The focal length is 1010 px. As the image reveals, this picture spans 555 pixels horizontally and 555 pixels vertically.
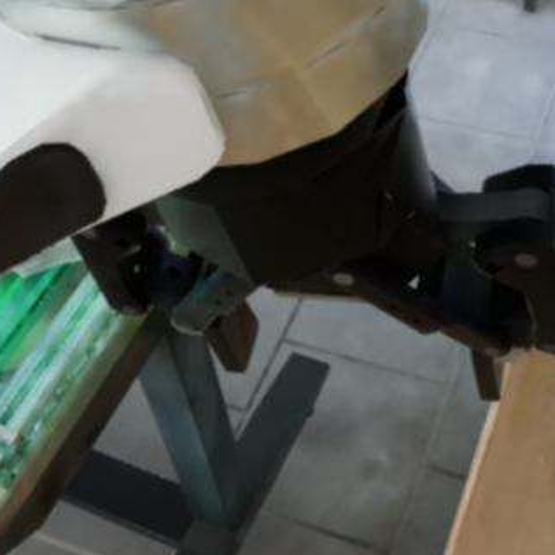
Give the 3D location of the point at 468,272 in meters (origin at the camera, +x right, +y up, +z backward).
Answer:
(0.057, 0.002, -0.298)

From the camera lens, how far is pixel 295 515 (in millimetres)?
1603

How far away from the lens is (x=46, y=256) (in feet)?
2.966

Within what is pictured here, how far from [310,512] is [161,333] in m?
0.679

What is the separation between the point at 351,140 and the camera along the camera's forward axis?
8.46 inches

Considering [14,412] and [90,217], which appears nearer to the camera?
[90,217]

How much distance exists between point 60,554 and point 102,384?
77.0 cm

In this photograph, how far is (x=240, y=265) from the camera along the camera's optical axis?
24.2cm

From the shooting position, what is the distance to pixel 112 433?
173.7 cm

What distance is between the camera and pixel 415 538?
155.5 cm

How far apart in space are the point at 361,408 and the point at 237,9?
61.95 inches

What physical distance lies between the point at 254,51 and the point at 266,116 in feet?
0.053

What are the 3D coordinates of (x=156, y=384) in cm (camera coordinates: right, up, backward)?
(-13.7, -12.1, -115.7)

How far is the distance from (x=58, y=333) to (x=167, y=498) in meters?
0.661

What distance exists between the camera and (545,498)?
0.643 m

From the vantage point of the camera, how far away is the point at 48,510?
3.007 ft

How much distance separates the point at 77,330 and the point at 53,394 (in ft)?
0.199

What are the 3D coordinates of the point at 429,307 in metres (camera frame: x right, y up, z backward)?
(0.043, -0.008, -0.285)

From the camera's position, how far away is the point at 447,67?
222.9 centimetres
